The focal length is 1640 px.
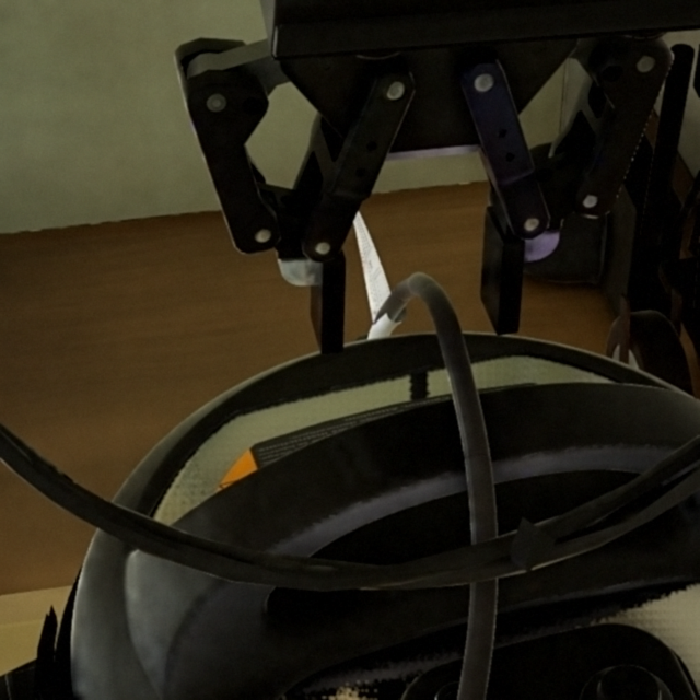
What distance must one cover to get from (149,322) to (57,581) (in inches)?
18.59

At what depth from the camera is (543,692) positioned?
1.531 feet

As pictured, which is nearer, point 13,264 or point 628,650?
point 628,650

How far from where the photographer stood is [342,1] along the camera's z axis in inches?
13.13

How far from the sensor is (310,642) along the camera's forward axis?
490 millimetres

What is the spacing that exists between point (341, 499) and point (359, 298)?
1.81m

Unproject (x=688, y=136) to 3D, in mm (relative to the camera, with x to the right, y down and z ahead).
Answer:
(472, -298, 2286)

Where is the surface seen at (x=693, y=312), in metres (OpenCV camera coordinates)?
(0.397, -0.044, 1.891)

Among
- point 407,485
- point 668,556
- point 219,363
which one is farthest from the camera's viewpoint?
point 219,363

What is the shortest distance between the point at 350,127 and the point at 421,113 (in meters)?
0.02

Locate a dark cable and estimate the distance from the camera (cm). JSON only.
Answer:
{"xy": [475, 430], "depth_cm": 47.6}

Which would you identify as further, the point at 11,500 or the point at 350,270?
the point at 350,270

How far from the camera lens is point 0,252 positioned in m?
2.38

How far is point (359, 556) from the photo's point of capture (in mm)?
508

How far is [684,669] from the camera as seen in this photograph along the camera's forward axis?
48.6cm

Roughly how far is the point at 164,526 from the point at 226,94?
125mm

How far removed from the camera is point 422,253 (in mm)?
2359

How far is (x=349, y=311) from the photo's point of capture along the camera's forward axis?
7.421 ft
